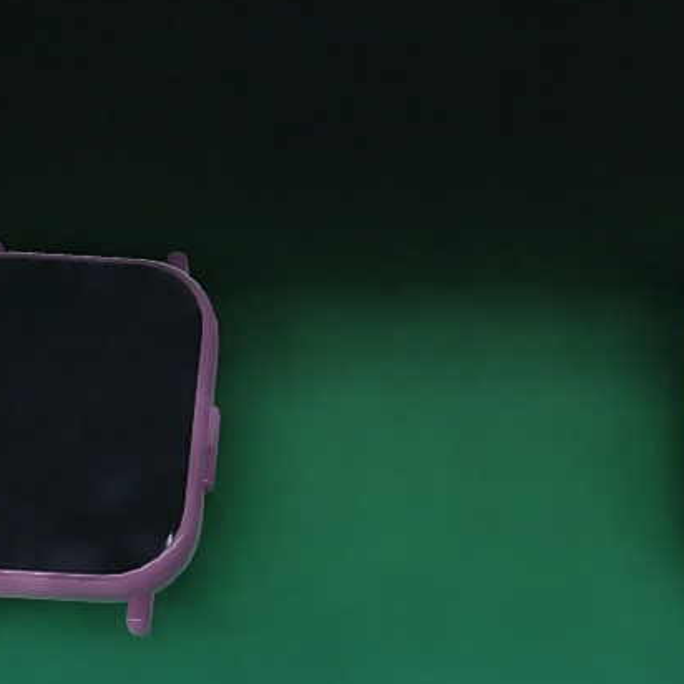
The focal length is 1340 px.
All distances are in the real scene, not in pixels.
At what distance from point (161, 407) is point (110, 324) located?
0.013 meters

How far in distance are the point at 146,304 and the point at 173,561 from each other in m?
0.034

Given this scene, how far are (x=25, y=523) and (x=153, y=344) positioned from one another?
2.7cm

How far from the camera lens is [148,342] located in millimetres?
168

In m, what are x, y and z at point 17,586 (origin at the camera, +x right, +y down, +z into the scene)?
(-0.038, 0.029, 0.155)

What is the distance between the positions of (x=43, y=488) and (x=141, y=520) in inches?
0.49

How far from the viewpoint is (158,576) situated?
0.156 meters

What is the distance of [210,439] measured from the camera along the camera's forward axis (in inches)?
6.51

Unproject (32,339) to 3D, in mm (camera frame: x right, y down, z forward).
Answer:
(-39, 0, 168)

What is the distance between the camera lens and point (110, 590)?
155 millimetres

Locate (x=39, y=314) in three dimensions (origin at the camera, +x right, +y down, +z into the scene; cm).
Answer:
(-3.8, -0.3, 16.9)

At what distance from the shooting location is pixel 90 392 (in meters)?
0.165

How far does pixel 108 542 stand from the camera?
15.6 cm

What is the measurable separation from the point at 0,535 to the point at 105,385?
2.2cm

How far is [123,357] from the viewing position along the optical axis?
16.7 cm

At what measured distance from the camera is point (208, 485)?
16.3 centimetres

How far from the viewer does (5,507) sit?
0.517 feet
